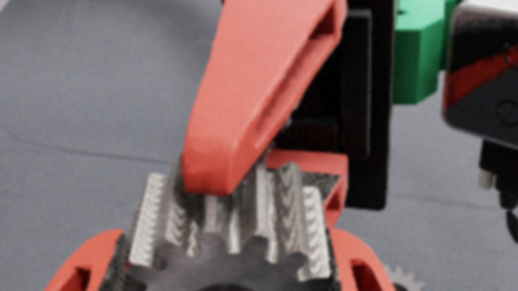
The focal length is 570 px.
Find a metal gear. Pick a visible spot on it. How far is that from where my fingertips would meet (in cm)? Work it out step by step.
Where the fingertips would meet: pixel (225, 232), depth ~ 11.6 cm
Metal gear: pixel (169, 283), depth ~ 10.2 cm
Forward = object depth - fingertip depth = 10.2 - 11.6 = -1.4 cm
Right of the fingertips ~ -0.9 cm
Down from the fingertips ~ 0.7 cm
Straight-line distance = sqrt(forward**2 + right**2 + down**2) = sqrt((-1.4)**2 + (-0.9)**2 + 0.7**2) = 1.8 cm
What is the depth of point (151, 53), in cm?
50.6
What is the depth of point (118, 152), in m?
0.406
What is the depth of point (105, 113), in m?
0.435
